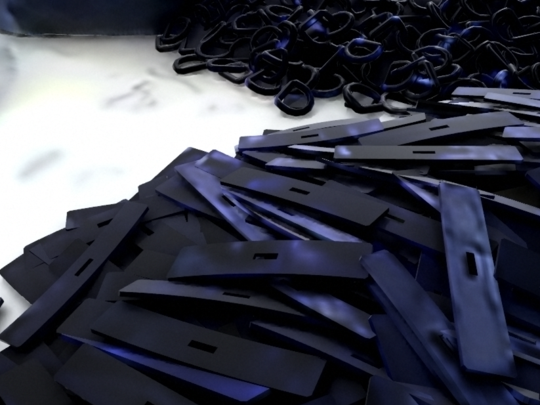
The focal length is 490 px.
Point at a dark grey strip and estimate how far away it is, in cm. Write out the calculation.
Position in the image: (477, 123)
Endpoints: (358, 143), (515, 117)
Span in pixels = √((515 - 358)² + (143 - 117)²) = 159 px
True span ≈ 9.7 cm
Depth = focal length × true span / span in pixels = 490 × 9.7 / 159 = 29.9 cm
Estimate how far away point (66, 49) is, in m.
0.500
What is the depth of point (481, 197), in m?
0.231
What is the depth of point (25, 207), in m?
0.319
